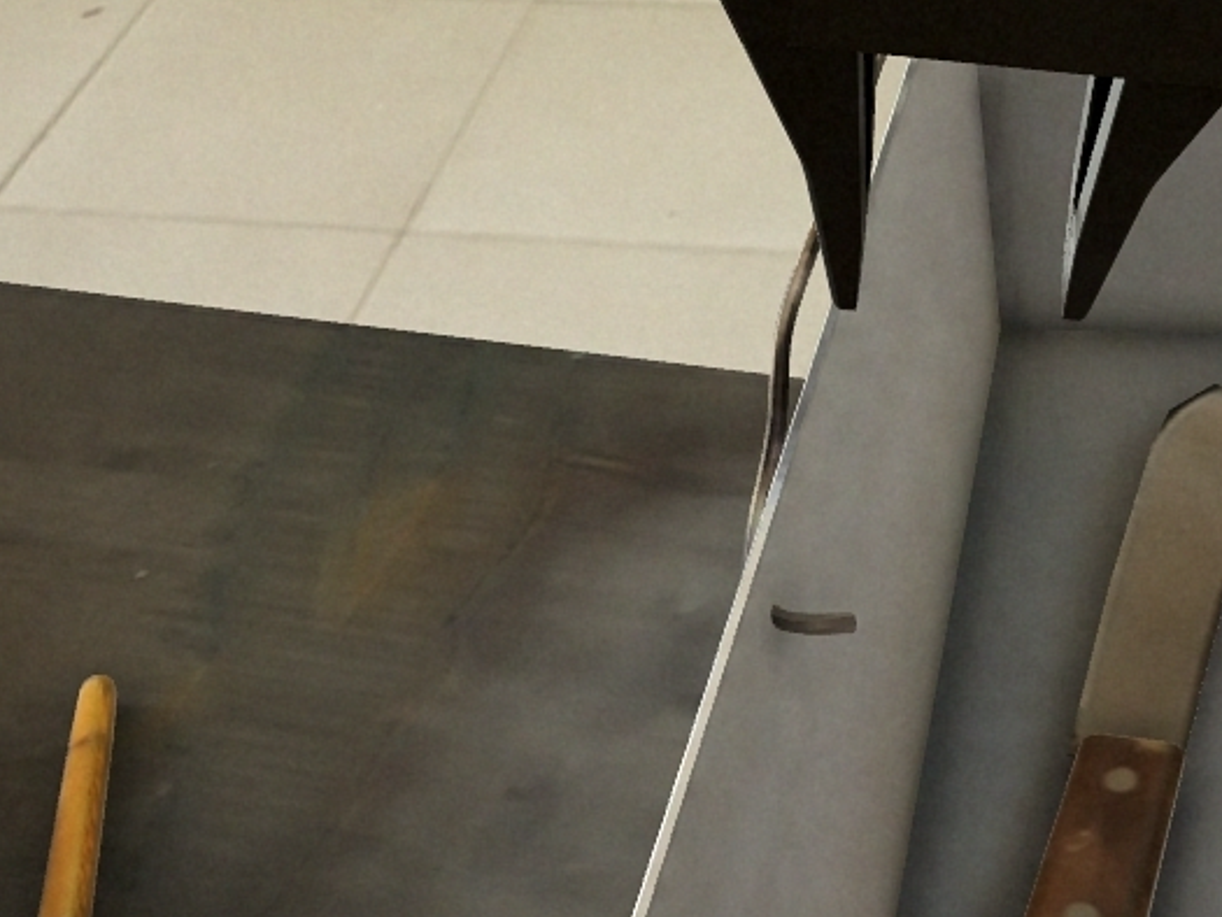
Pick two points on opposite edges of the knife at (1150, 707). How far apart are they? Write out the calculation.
True span ≈ 2.3 cm
Edge pixels: (1082, 689), (1193, 719)
Span in the image = √((1193 − 1082)² + (719 − 689)²) = 115 px
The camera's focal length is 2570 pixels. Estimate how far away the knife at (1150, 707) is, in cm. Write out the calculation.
Distance from the camera = focal length × true span ÷ span in the image = 2570 × 2.3 ÷ 115 = 51.4 cm
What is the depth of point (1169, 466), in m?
0.561
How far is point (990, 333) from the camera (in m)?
0.603
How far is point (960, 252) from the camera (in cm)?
55.3
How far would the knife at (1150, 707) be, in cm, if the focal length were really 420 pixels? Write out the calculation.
Distance from the camera = focal length × true span ÷ span in the image = 420 × 2.3 ÷ 115 = 8.4 cm
